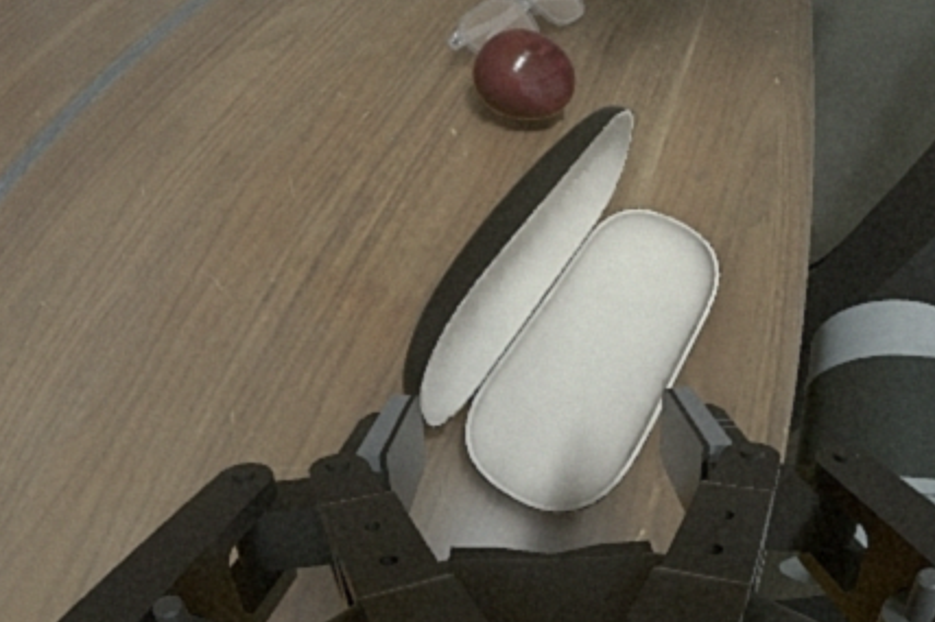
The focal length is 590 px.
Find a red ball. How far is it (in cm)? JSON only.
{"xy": [542, 88], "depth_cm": 31.0}
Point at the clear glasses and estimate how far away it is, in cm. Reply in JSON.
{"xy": [507, 14], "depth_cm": 36.2}
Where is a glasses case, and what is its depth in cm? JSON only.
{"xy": [630, 335], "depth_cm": 27.4}
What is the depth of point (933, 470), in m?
0.456
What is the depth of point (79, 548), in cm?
16.7
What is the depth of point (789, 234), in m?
0.341
